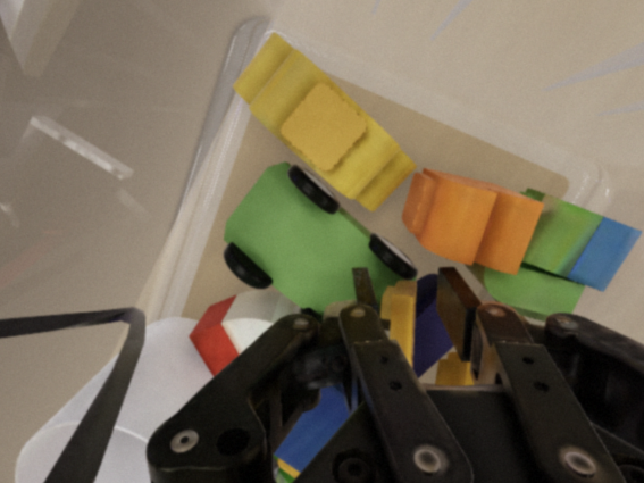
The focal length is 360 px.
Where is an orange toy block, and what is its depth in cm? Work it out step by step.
Position in the image: (501, 232)
Edge pixels: (405, 202), (531, 238)
Span in the image = √((531 - 405)² + (238 - 202)²) = 131 px
Actual span ≈ 5.8 cm
Distance from the camera = focal length · actual span / span in the image = 360 · 5.8 / 131 = 15.9 cm
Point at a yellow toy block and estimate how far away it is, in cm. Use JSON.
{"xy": [331, 141], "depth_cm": 14.6}
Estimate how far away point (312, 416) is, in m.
0.172
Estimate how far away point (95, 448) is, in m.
0.019
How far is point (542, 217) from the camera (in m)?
0.161
